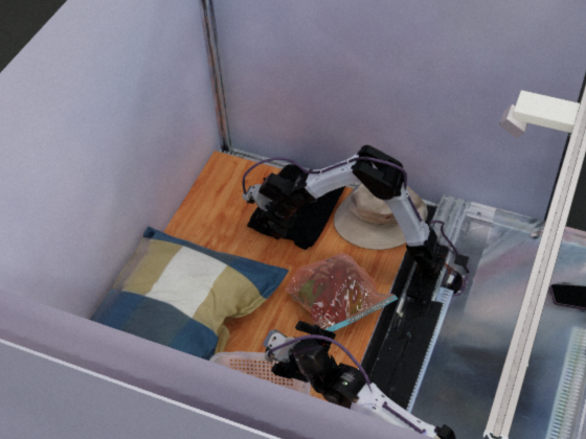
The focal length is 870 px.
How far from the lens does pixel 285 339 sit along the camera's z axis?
6.315ft

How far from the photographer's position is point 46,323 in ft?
4.60

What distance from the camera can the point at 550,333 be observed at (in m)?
2.34

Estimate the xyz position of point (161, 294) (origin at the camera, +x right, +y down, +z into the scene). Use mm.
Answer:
(-345, 197, 2294)

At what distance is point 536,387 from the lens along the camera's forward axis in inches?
88.19

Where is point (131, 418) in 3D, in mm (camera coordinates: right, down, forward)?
(-248, 306, 1340)

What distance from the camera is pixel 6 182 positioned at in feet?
6.00

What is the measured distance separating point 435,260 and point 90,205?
939mm

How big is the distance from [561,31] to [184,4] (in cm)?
98.6

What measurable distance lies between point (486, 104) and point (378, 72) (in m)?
0.31

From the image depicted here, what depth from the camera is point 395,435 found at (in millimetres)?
1220

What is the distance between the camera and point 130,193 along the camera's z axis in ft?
7.77

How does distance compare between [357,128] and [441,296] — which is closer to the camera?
[441,296]

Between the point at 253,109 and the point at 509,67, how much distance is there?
840mm

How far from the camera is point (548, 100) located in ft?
4.89

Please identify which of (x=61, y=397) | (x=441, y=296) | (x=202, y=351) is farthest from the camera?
(x=441, y=296)

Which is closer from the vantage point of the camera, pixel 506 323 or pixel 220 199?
pixel 506 323
